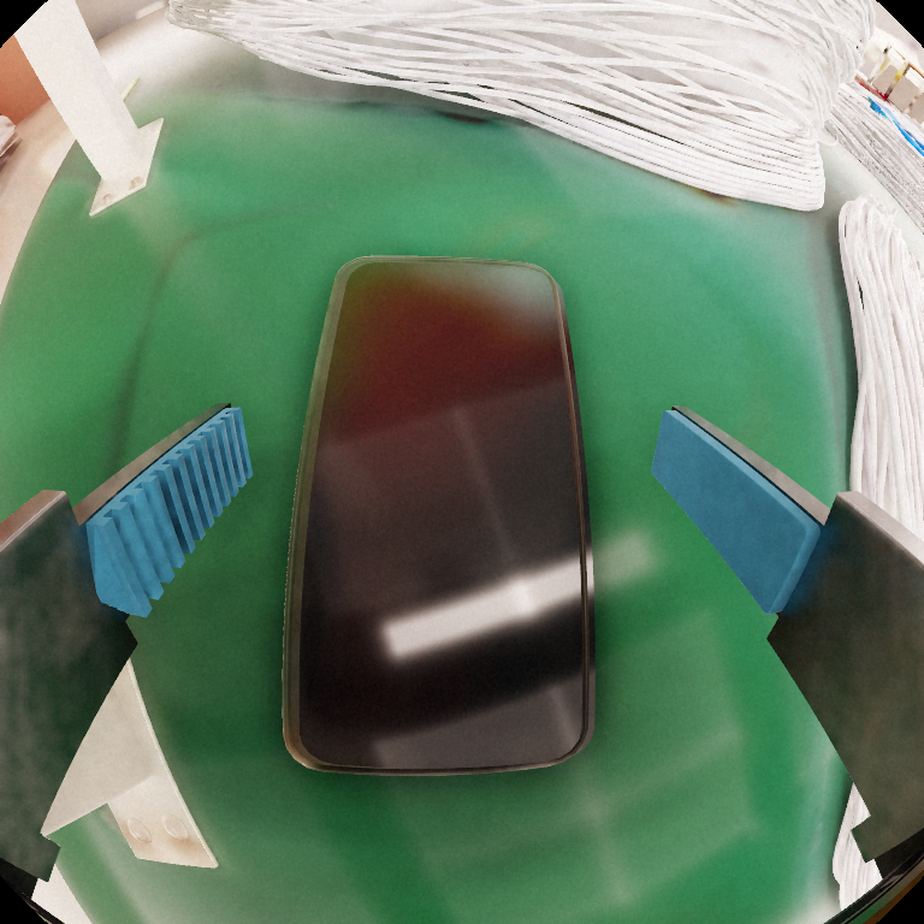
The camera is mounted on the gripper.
EE-frame vertical error the black phone = 0.9 in down
nearest fingertip candidate point (x=350, y=5) vs the white post @ (x=123, y=175) = point (x=350, y=5)
gripper tip distance to point (x=473, y=418) = 1.3 in
Euclidean distance to point (x=752, y=188) from fingertips = 9.2 in
the black phone along-axis distance ahead of gripper = 0.7 in
